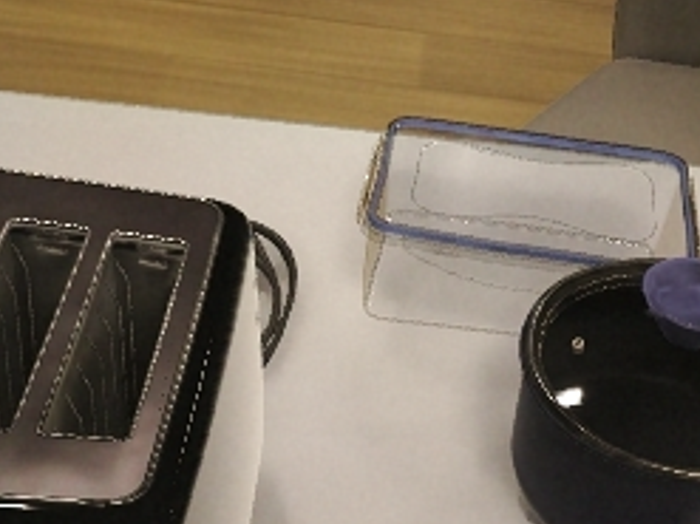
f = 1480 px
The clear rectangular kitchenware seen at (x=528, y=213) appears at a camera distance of 0.879 meters.
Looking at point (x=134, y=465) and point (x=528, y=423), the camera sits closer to point (x=134, y=465).
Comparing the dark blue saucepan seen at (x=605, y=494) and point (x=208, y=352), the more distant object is the dark blue saucepan seen at (x=605, y=494).
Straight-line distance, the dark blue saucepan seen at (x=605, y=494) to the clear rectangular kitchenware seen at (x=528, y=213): 0.209 meters.
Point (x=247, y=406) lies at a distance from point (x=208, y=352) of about 0.083 meters.
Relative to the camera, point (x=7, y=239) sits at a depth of 0.688 meters.
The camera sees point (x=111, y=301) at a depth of 0.699 meters.
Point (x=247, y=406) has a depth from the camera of 0.704 meters.
